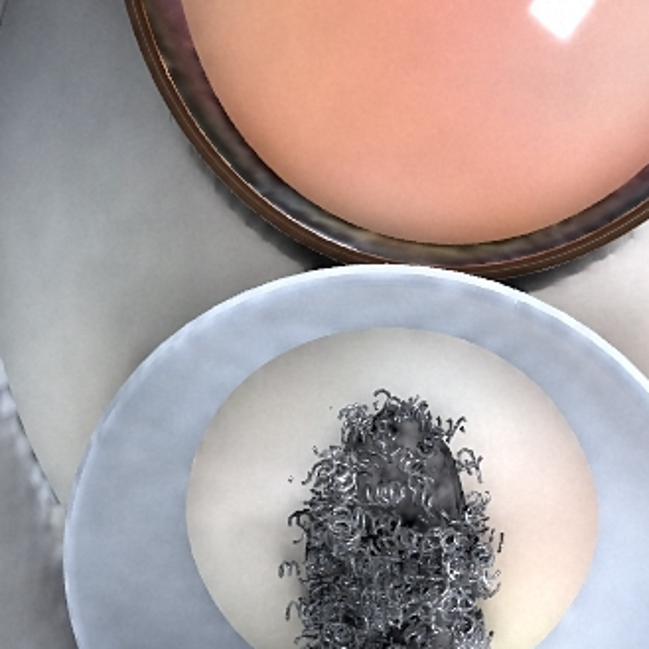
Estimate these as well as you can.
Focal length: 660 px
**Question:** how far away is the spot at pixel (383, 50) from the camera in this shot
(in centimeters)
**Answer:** 14.1 cm

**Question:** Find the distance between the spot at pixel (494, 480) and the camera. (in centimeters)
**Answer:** 15.8 cm

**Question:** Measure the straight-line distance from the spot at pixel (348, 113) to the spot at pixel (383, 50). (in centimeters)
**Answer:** 1.3 cm

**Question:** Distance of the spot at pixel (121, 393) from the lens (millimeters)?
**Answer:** 137 mm

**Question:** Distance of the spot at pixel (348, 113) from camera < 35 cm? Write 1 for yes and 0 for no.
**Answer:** 1

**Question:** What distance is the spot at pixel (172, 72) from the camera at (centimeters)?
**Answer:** 14.0 cm

